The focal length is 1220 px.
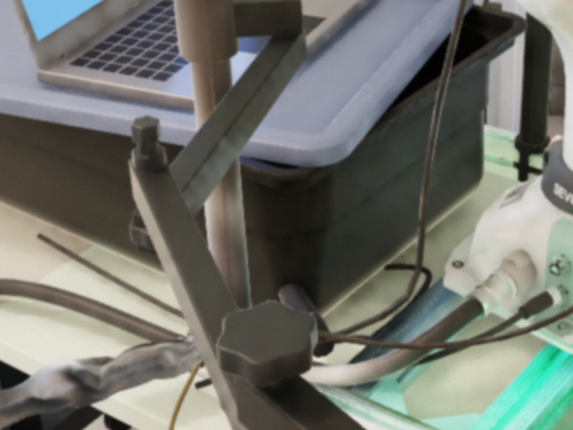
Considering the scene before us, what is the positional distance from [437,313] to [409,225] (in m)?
0.134

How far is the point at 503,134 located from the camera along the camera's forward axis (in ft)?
4.497

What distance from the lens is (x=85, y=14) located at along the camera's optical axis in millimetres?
1187

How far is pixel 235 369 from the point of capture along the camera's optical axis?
447mm

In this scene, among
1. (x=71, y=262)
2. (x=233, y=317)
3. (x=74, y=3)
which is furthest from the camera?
(x=71, y=262)

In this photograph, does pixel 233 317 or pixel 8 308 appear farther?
pixel 8 308

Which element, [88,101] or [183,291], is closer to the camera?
[183,291]

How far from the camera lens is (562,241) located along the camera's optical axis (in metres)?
1.002

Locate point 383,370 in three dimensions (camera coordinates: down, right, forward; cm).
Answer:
(12.7, 7.9, 99.3)

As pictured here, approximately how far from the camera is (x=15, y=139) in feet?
4.094

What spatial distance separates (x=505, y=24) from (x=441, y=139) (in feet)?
0.499

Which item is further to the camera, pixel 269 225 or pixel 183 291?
pixel 269 225

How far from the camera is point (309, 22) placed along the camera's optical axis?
119.9cm

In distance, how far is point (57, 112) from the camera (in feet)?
3.531

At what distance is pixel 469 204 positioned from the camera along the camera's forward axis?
1319mm

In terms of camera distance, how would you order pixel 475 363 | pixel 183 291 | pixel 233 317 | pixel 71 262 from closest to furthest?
pixel 233 317 → pixel 183 291 → pixel 475 363 → pixel 71 262

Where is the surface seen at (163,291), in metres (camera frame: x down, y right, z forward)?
(0.076, -0.122, 1.208)

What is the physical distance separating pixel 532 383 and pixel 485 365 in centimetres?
8.2

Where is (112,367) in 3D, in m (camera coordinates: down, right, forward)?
(0.128, -0.146, 1.028)

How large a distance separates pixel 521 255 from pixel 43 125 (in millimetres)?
480

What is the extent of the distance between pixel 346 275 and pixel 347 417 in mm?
689

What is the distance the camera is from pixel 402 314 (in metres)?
1.091

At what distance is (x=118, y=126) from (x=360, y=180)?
21.6cm
